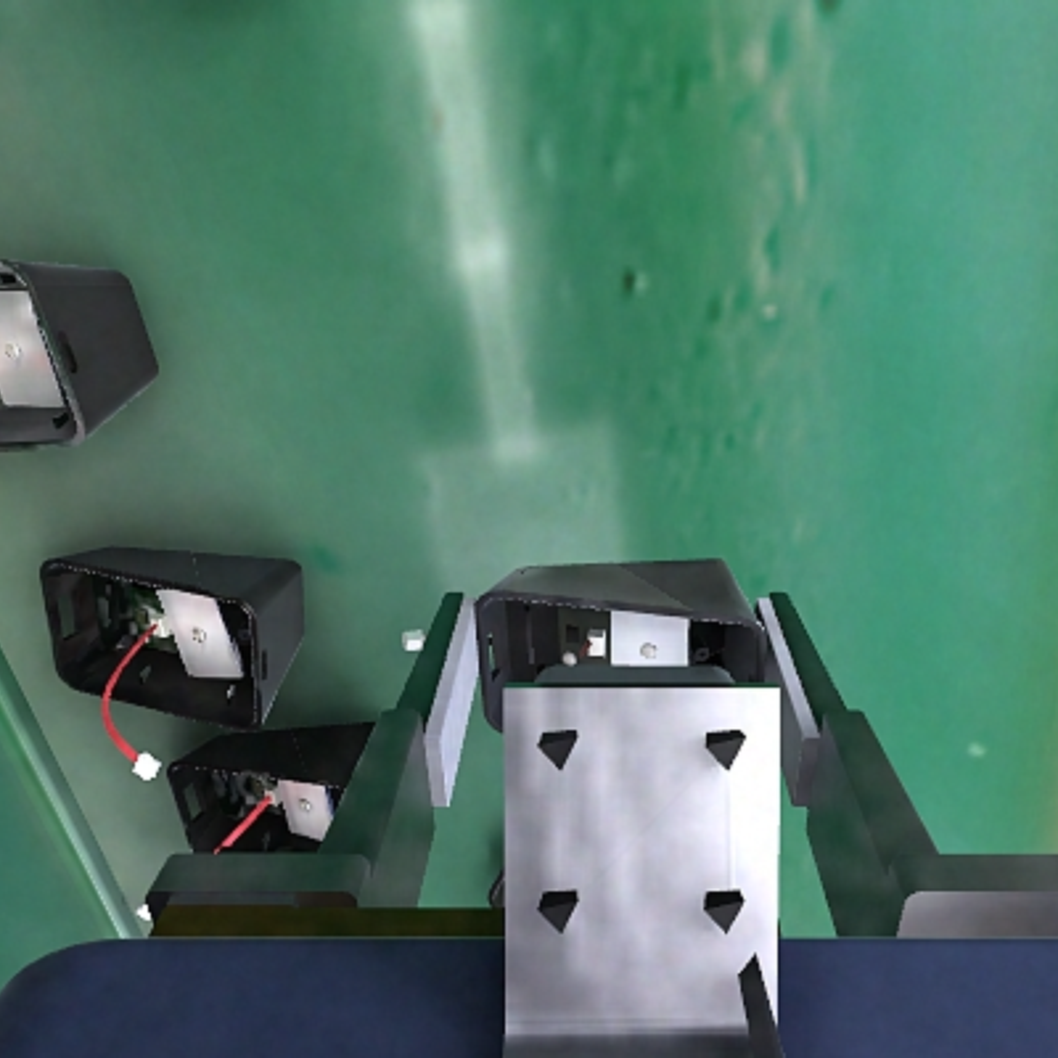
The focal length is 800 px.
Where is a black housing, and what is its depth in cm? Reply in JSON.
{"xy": [160, 659], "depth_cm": 23.9}
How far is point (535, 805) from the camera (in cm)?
7.8
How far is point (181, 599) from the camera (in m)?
0.223
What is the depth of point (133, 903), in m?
0.278
